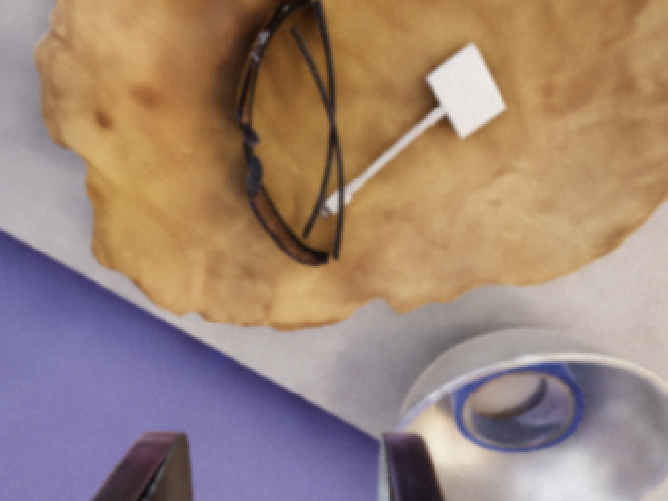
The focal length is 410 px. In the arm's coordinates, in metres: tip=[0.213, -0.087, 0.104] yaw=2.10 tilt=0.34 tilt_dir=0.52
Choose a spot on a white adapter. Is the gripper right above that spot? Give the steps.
White adapter: pixel (477, 89)
Where the gripper would land: (326, 156)
Gap right in the image ≈ 0.079 m
Gap up in the image ≈ 0.037 m
Image right, in the arm's axes = (cos(yaw), sin(yaw)) = (cos(2.10), sin(2.10)) = (-0.505, 0.863)
Image up, in the arm's axes = (-sin(yaw), cos(yaw)) = (-0.863, -0.505)
Move = gap right × image right + gap up × image up = 0.079 × (-0.505, 0.863) + 0.037 × (-0.863, -0.505) = (-0.072, 0.049) m
Goal = tip + move = (0.213, -0.087) + (-0.072, 0.049) = (0.141, -0.038) m
Distance to move = √((-0.072)² + 0.049²) = 0.087 m
Lined up (within 0.02 m)? 0.087 ≥ 0.02, so no
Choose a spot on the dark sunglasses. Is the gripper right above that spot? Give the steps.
Dark sunglasses: pixel (268, 217)
Where the gripper would land: (326, 156)
Gap right in the image ≈ -0.031 m
Gap up in the image ≈ -0.026 m
Image right, in the arm's axes = (cos(yaw), sin(yaw)) = (cos(2.10), sin(2.10)) = (-0.505, 0.863)
Image up, in the arm's axes = (-sin(yaw), cos(yaw)) = (-0.863, -0.505)
Move = gap right × image right + gap up × image up = -0.031 × (-0.505, 0.863) + (-0.026) × (-0.863, -0.505) = (0.038, -0.014) m
Goal = tip + move = (0.213, -0.087) + (0.038, -0.014) = (0.251, -0.101) m
Distance to move = √(0.038² + (-0.014)²) = 0.040 m
Lined up (within 0.02 m)? 0.040 ≥ 0.02, so no
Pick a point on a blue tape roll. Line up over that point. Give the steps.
Blue tape roll: pixel (564, 401)
Where the gripper would land: (326, 156)
Gap right in the image ≈ 0.177 m
Gap up in the image ≈ -0.180 m
Image right, in the arm's axes = (cos(yaw), sin(yaw)) = (cos(2.10), sin(2.10)) = (-0.505, 0.863)
Image up, in the arm's axes = (-sin(yaw), cos(yaw)) = (-0.863, -0.505)
Move = gap right × image right + gap up × image up = 0.177 × (-0.505, 0.863) + (-0.180) × (-0.863, -0.505) = (0.066, 0.244) m
Goal = tip + move = (0.213, -0.087) + (0.066, 0.244) = (0.279, 0.157) m
Distance to move = √(0.066² + 0.244²) = 0.253 m
Lined up before moving (within 0.02 m)? 0.253 ≥ 0.02, so no
